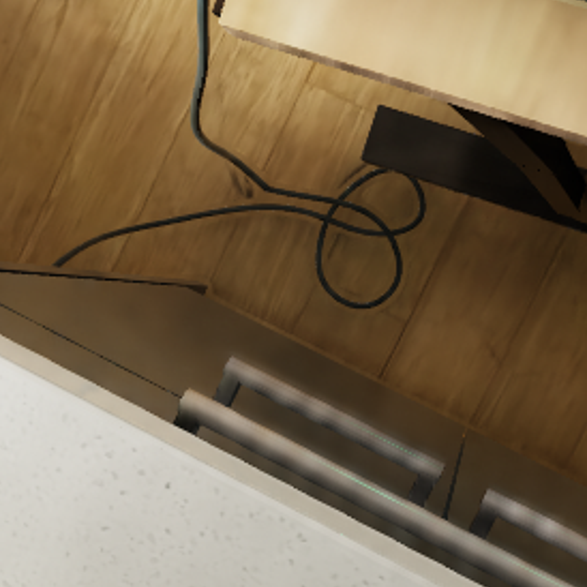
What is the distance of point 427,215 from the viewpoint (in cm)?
138.9

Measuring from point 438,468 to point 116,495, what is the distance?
27.1cm

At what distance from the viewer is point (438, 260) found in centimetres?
138.5

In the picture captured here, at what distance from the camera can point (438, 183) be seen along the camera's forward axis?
4.174 feet

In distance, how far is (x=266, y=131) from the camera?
1.435m

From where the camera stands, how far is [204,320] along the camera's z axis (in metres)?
1.112

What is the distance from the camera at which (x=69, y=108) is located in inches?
58.76

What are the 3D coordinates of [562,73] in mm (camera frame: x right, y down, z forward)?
(153, -125, 577)

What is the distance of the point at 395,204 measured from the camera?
1.397 m

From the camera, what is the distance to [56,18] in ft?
4.916

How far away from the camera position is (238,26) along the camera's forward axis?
61.4cm

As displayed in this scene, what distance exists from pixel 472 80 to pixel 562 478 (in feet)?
2.412

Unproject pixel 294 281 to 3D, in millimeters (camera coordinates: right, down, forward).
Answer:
(2, -16, 1423)

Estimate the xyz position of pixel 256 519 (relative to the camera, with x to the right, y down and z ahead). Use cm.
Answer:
(-1.8, 10.9, 48.7)
